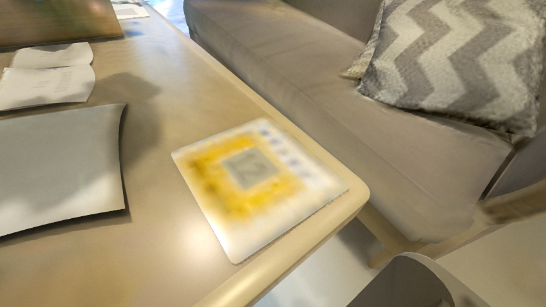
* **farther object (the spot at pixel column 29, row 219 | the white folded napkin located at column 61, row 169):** The white folded napkin located at column 61, row 169.
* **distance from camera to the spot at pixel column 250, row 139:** 191 millimetres.
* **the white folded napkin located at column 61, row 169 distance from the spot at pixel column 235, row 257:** 137 millimetres.
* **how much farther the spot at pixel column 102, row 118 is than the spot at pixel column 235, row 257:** 58 millimetres.
